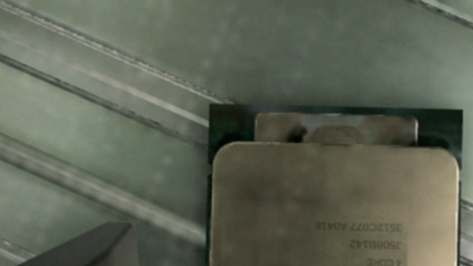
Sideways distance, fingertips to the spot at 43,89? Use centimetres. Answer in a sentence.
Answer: The lateral move that lines the hand up with the spot at 43,89 is 5.3 cm left.
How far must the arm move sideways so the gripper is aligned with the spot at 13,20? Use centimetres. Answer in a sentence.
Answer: Relative to the jaws, the side-to-side position of the spot at 13,20 is 6.4 cm left.
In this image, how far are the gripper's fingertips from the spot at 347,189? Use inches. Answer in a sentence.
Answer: The separation between the fingertips and the spot at 347,189 measures 0.7 in.
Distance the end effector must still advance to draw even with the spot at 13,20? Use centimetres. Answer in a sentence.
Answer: Along where the gripper points, the separation between its tips and the spot at 13,20 is 4.6 cm.
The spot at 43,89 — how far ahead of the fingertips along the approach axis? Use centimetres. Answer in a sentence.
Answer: The forward offset of the spot at 43,89 from the gripper's fingertips along the approach axis is 2.8 cm.
